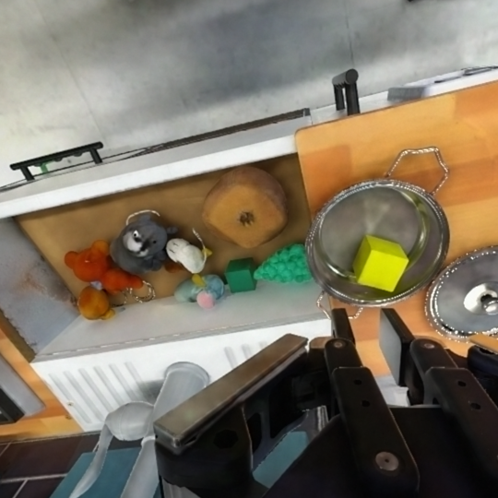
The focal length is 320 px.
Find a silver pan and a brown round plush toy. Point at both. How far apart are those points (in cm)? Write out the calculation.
Silver pan: pixel (407, 206), depth ≈ 23.9 cm
Brown round plush toy: pixel (251, 200), depth ≈ 27.7 cm
Gap across the image ≈ 12.2 cm
Depth gap = 27.7 − 23.9 = 3.8 cm
Straight-line distance = √(gap across the image² + depth gap²) = √(12.2² + 3.8²) = 12.8 cm
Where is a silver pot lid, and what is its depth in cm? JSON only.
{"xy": [461, 295], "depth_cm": 27.1}
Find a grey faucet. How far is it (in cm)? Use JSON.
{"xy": [139, 492], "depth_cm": 23.3}
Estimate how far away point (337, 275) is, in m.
0.266
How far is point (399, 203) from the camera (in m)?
0.238
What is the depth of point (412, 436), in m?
0.079
